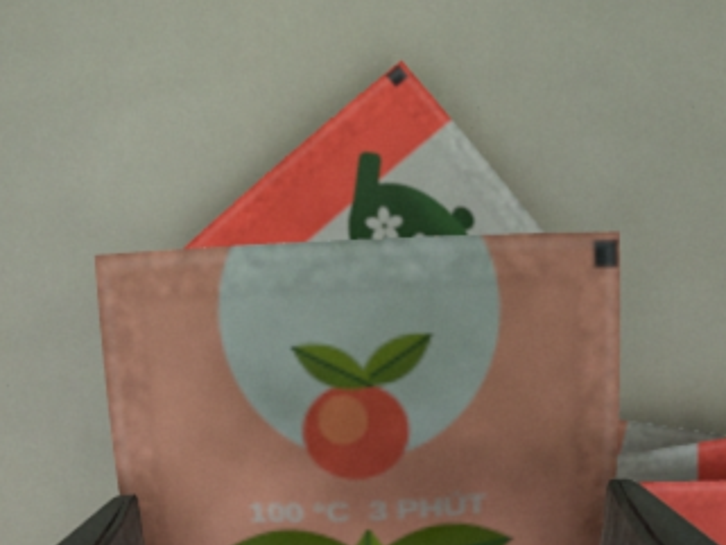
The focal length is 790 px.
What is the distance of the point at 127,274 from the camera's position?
95 millimetres

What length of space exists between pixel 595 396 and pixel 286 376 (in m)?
0.039

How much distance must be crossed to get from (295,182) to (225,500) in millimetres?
77

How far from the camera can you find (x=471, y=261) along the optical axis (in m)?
0.095

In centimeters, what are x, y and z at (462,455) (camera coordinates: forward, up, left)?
(9.5, -2.2, -1.2)

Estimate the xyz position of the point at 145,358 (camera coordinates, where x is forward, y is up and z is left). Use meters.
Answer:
(0.096, -0.010, 0.027)

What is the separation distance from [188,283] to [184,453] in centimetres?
2.1

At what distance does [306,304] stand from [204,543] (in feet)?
0.112

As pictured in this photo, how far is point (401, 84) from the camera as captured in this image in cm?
15.5

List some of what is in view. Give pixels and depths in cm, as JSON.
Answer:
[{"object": "pink tea packet", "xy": [374, 451], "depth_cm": 9.5}]

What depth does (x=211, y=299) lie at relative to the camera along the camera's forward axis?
0.312 feet

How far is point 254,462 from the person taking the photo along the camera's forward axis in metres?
0.095

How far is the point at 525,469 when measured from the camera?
0.096 m

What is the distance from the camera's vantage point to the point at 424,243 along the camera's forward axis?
0.311 feet

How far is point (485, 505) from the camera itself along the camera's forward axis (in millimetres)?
95
